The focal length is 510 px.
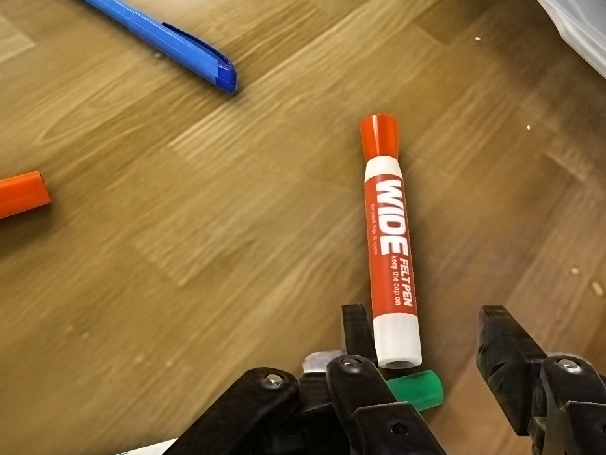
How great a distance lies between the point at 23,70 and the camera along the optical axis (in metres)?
0.237

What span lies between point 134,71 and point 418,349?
0.182 m

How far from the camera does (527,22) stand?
1.091ft

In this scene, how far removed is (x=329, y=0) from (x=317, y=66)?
55 mm

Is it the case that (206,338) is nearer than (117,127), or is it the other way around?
(206,338)

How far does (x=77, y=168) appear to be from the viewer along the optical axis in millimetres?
220

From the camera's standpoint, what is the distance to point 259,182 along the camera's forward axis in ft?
0.770

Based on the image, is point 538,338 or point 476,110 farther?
point 476,110

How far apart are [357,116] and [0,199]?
0.164m

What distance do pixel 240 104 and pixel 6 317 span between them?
0.137 metres

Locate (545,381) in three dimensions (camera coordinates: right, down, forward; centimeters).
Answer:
(5.5, 3.5, 11.6)

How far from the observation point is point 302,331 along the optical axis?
20.7 cm

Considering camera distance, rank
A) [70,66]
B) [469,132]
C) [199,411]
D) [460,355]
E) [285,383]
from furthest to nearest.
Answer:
1. [469,132]
2. [70,66]
3. [460,355]
4. [199,411]
5. [285,383]

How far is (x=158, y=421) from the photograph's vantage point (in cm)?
18.2

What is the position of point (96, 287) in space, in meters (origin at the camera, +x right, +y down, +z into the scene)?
(-0.079, 0.023, 0.199)

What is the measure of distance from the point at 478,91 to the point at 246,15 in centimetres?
13.7

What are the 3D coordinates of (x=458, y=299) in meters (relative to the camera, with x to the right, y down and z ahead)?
(0.069, 0.032, 0.228)

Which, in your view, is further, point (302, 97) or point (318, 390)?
point (302, 97)

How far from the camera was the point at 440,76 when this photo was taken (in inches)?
11.48

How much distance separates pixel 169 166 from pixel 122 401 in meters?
0.100

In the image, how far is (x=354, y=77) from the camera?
27.8cm

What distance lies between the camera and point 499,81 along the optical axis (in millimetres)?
300

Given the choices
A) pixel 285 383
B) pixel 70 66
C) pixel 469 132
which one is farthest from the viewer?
pixel 469 132
